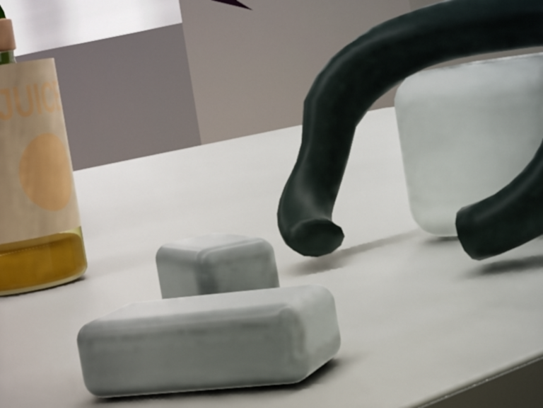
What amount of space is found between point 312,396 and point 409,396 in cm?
3.2

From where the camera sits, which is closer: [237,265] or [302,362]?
[302,362]

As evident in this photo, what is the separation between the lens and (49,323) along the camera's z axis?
0.656m

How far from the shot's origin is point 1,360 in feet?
1.906

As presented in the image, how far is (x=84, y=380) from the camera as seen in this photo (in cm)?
47.8

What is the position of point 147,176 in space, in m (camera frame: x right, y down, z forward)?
(-0.121, -0.027, 1.517)

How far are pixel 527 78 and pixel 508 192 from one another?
81mm

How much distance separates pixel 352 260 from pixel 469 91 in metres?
0.092

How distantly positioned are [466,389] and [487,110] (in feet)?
0.892

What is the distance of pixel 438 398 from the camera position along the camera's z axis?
0.419 meters

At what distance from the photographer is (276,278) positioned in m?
0.534

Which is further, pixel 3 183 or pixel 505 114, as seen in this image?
pixel 3 183

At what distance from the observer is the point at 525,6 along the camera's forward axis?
0.671 metres

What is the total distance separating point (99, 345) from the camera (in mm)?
472

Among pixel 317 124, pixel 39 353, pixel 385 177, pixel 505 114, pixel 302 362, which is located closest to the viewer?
pixel 302 362

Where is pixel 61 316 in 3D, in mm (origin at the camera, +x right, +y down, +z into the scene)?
(-91, 48, 671)

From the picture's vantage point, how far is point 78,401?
48.4 cm
